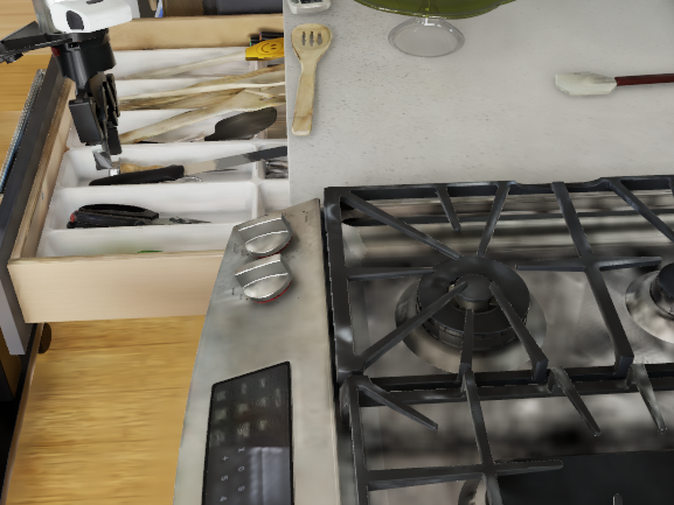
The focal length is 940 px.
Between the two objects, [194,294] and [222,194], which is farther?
[222,194]

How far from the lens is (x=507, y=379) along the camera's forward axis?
0.87 metres

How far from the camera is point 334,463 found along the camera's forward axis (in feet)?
2.56

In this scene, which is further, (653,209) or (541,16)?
(541,16)

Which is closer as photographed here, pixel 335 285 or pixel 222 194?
pixel 335 285

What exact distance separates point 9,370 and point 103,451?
0.27 metres

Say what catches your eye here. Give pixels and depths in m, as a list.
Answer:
- stove grate (349, 366): 0.849 m
- range knob (269, 229): 1.005 m
- open drawer (7, 281): 1.130 m
- kitchen utensil (591, 83): 1.284 m
- knife (123, 179): 1.333 m

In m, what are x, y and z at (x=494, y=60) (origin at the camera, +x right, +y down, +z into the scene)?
(0.225, -0.275, 1.345)

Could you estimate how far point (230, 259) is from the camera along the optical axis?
102.7 cm

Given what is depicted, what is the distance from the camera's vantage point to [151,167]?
4.521 feet

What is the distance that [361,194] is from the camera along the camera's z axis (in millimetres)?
1051

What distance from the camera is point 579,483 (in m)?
0.80

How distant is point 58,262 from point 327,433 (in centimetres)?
48.1

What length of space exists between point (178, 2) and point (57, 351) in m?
0.91

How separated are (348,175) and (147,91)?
0.54 meters

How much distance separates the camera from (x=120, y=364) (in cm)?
212.9

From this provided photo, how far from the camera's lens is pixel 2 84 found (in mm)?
3034

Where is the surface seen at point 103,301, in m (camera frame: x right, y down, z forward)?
(-0.291, 0.061, 1.176)
